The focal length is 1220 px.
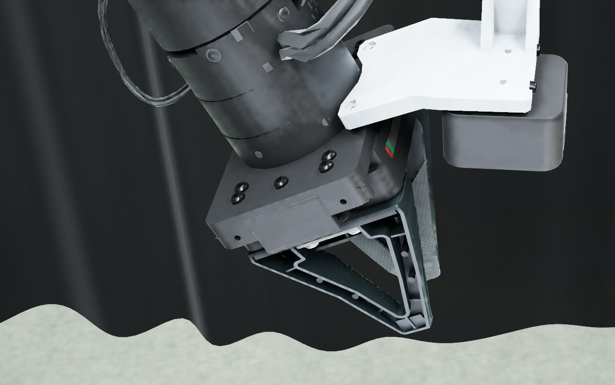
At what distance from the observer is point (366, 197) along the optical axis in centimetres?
42.4

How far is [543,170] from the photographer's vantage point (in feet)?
1.395

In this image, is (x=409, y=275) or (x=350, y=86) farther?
(x=409, y=275)

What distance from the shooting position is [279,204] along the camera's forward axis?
1.416 ft

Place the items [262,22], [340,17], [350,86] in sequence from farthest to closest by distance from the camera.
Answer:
[350,86]
[262,22]
[340,17]

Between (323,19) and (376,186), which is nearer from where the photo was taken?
(323,19)

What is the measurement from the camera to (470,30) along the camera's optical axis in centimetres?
44.8

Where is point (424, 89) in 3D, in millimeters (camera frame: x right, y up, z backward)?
(40, 35, -420)

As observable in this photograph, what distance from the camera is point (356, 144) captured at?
43.2 centimetres

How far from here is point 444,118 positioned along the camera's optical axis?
42.3cm

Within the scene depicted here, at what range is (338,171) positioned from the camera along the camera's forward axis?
0.424 metres

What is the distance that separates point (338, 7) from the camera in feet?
1.258

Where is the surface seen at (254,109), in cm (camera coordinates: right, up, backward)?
(-1.9, 2.9, -43.6)

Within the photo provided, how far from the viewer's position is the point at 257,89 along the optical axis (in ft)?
1.413

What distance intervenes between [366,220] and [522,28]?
0.089m

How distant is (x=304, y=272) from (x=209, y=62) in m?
0.103

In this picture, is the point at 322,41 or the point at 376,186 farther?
the point at 376,186

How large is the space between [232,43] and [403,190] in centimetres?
8.3

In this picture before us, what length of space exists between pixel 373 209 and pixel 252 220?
44mm

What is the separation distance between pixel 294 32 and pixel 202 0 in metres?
0.034

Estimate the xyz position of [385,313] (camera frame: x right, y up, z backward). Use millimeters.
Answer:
(32, -50, -503)

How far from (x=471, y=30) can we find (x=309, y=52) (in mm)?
80

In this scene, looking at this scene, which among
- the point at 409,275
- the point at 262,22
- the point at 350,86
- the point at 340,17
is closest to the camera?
the point at 340,17
